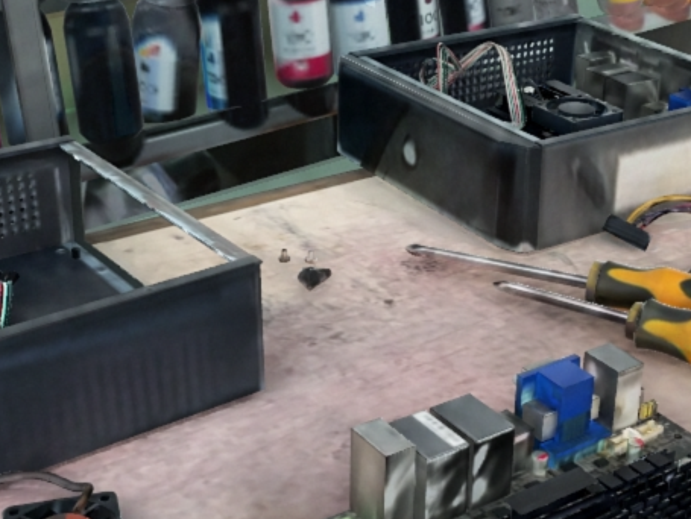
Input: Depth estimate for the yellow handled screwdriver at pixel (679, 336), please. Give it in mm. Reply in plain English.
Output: From the lens, the yellow handled screwdriver at pixel (679, 336) is about 596 mm away.
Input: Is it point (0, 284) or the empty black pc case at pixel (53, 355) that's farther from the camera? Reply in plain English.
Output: Out of point (0, 284) and the empty black pc case at pixel (53, 355), the one further from the camera is point (0, 284).
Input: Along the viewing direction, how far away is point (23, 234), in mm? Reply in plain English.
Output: Point (23, 234) sits 696 mm from the camera.
